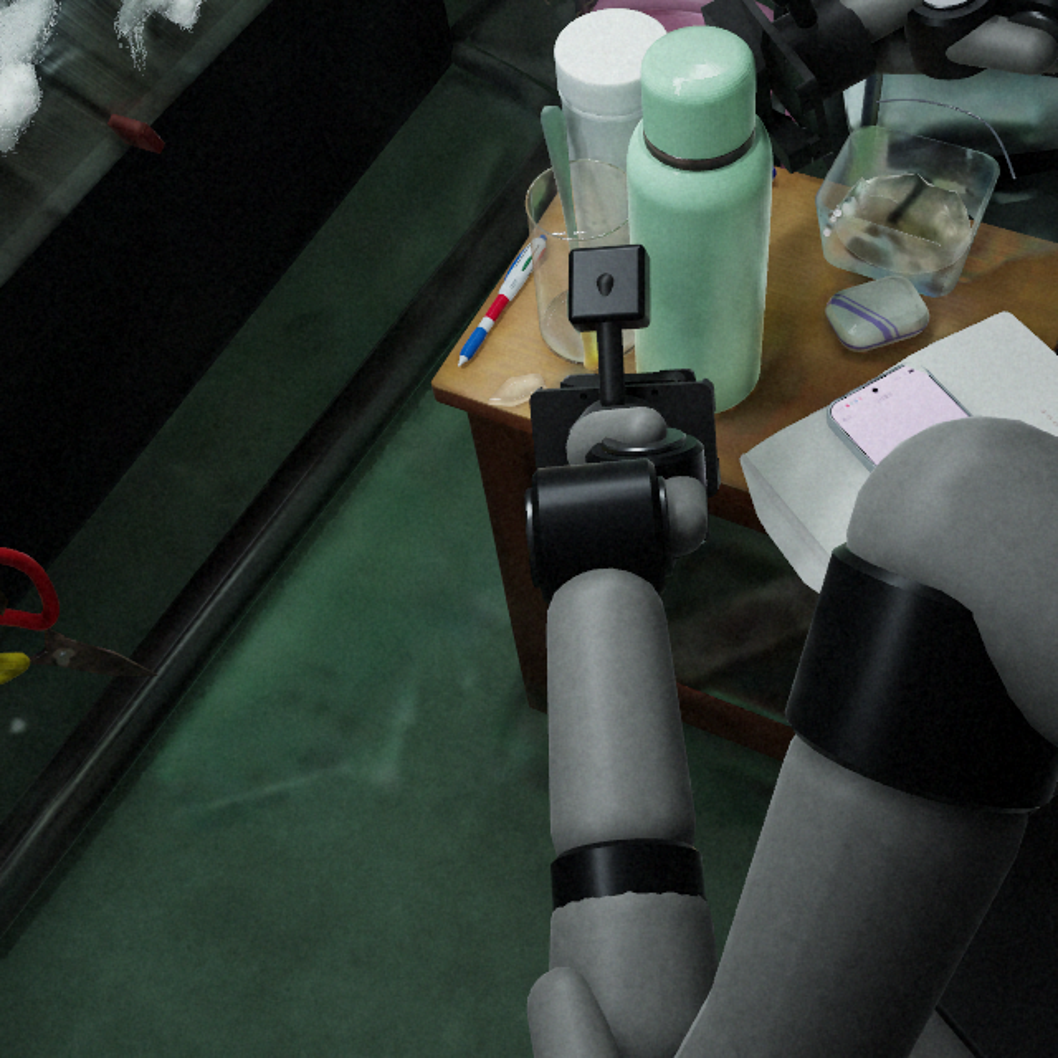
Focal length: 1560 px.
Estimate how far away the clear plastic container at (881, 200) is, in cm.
106.6
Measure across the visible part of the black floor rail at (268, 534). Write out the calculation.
Real span ≈ 6.1 cm
Edge pixels: (241, 514), (292, 552)
Span in the image = √((292 − 241)² + (552 − 514)²) = 64 px
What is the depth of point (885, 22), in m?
0.917
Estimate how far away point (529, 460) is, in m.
1.102
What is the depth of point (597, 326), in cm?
83.6
